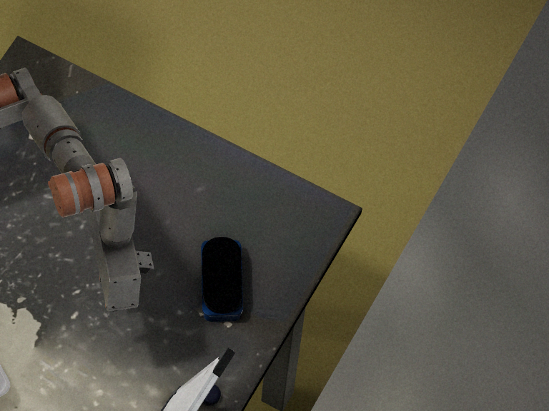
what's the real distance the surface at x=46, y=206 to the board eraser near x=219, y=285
The distance separating the surface at x=46, y=206 and the board eraser near x=219, y=285 is roughly 0.31 m.

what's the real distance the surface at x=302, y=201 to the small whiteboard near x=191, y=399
The distance separating the surface at x=302, y=201 and the small whiteboard near x=191, y=399 is roughly 0.50 m.

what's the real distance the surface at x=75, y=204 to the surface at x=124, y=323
The distance separating the surface at x=75, y=204 and the surface at x=124, y=323 is roughly 0.45 m.

